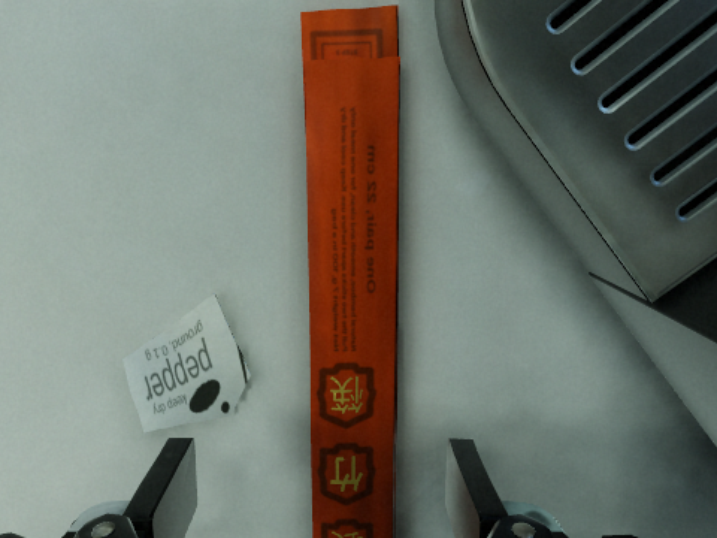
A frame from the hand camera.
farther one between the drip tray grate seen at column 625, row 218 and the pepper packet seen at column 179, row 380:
The pepper packet.
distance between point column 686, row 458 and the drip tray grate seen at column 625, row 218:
10.5cm.
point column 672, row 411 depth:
19.0cm.
